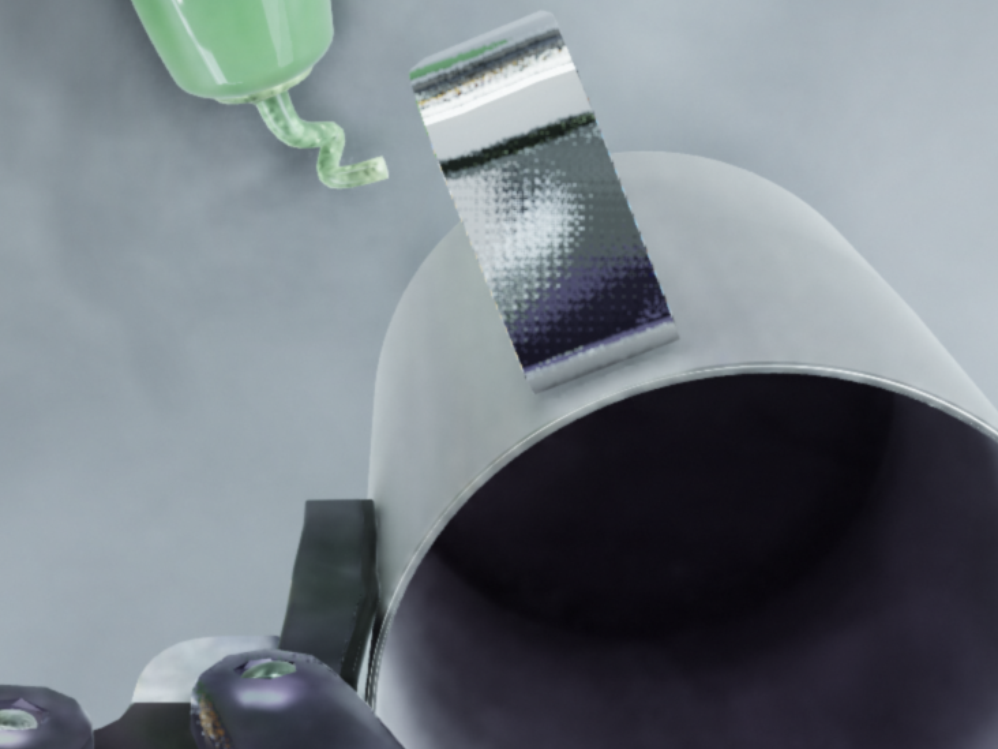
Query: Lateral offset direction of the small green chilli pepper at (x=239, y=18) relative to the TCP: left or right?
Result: left
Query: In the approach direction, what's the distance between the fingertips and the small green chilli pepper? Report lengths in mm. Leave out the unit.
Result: 61
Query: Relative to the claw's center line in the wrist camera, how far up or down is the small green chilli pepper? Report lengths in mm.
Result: up 54
